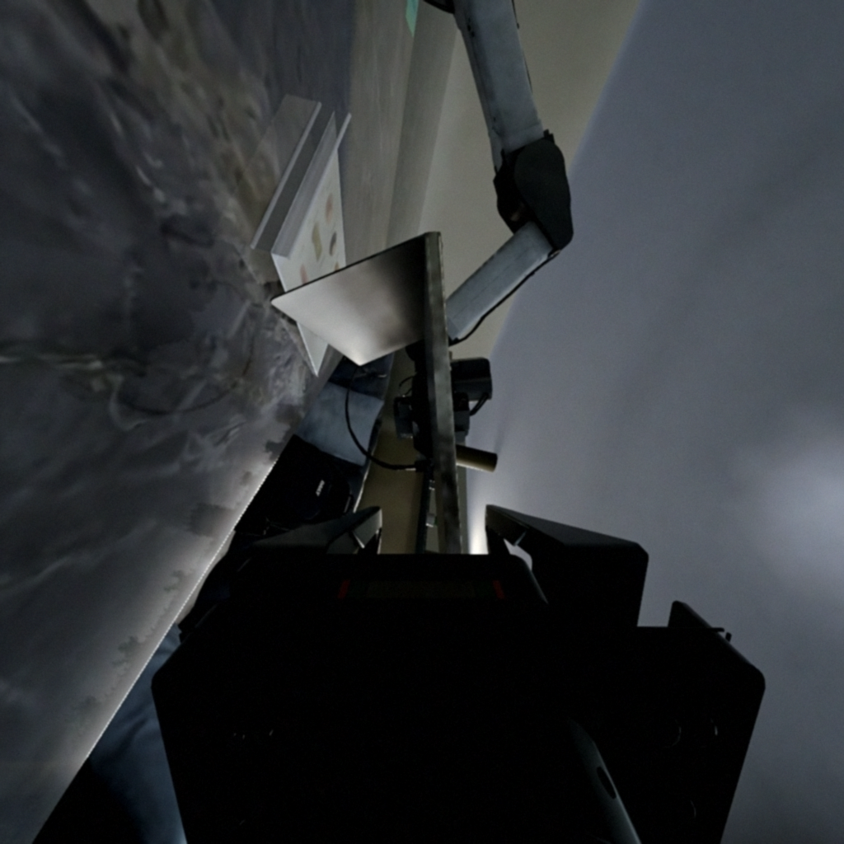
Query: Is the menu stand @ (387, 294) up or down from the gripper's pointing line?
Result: It's up.
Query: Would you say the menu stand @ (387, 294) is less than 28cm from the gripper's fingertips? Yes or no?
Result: Yes
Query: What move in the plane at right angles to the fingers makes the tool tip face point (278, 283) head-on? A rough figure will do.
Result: Shift it 17cm to the left and 17cm up.
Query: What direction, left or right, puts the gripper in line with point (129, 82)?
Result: Left, judging by the image.
